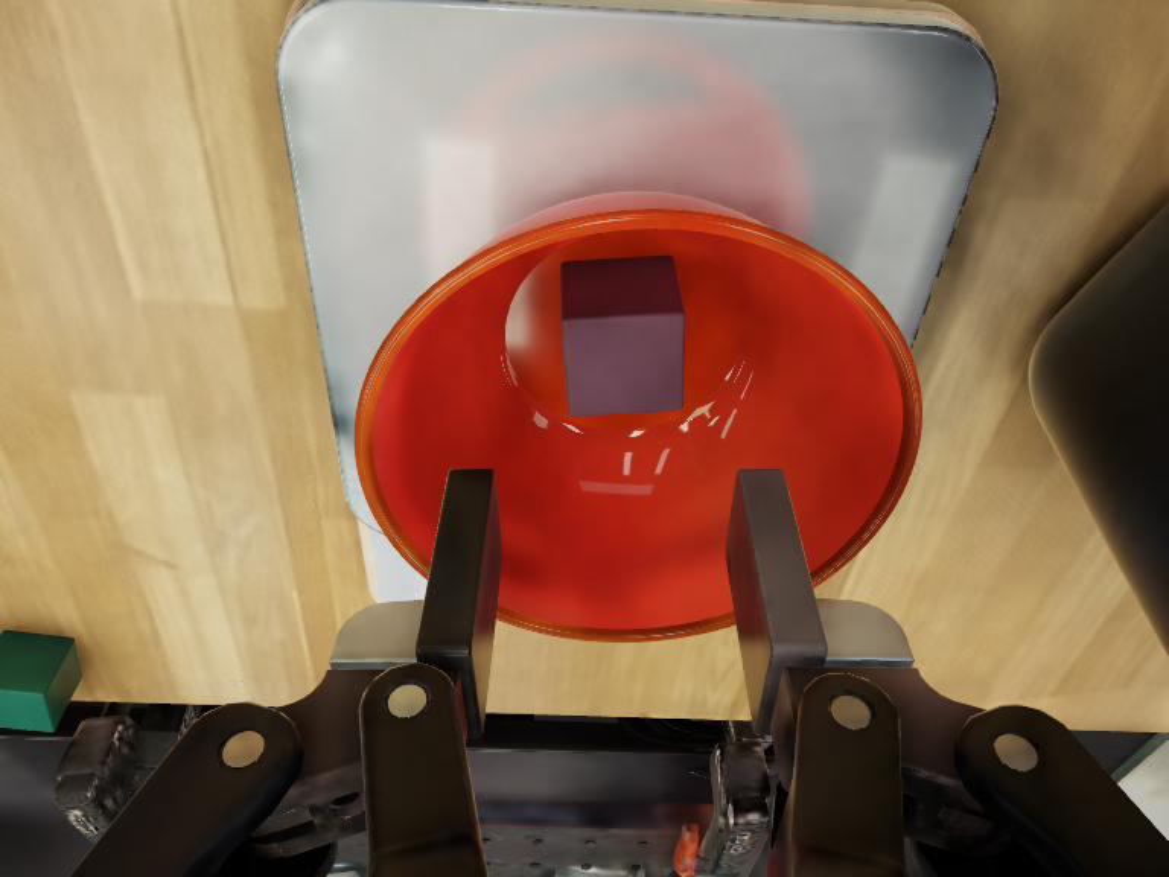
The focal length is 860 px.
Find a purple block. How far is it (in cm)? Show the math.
Location: (644, 308)
Edges: (619, 257), (628, 414)
Apparent size = sqrt((628 - 619)^2 + (414 - 257)^2) = 157 px
Actual size: about 3.5 cm
Distance from the camera = focal length * actual size / apparent size = 860 * 3.5 / 157 = 19.2 cm
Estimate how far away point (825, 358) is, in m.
0.191
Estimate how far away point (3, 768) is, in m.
0.387
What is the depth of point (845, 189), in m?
0.189
